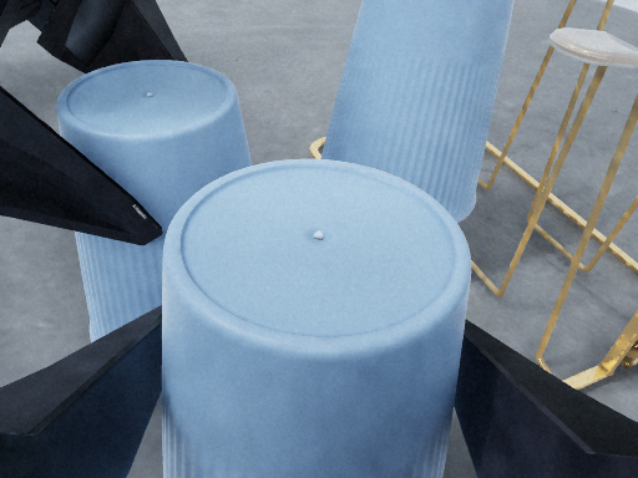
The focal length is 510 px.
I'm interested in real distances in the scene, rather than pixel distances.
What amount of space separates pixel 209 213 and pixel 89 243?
94mm

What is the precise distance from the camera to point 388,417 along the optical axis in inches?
3.32

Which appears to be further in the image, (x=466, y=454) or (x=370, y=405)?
(x=466, y=454)

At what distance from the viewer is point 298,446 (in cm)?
8.4

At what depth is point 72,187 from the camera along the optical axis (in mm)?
141

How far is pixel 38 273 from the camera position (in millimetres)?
263

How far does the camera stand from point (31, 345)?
0.229 meters

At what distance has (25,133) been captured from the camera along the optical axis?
132 millimetres

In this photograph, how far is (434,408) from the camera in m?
0.093

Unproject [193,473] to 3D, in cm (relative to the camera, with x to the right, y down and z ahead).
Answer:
(-2.5, 4.6, 10.1)

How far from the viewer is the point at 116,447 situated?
96mm

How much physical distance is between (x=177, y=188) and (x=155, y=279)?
0.035m

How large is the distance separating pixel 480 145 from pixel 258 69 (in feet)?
0.974

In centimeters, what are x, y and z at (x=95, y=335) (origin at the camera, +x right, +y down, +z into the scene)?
(-9.2, 4.0, 21.2)

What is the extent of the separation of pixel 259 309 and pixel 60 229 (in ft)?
0.821

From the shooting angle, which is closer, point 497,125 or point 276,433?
point 276,433

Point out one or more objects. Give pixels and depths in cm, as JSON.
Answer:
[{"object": "gold wire cup holder", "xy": [597, 54], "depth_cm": 13.8}]

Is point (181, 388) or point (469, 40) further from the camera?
point (469, 40)
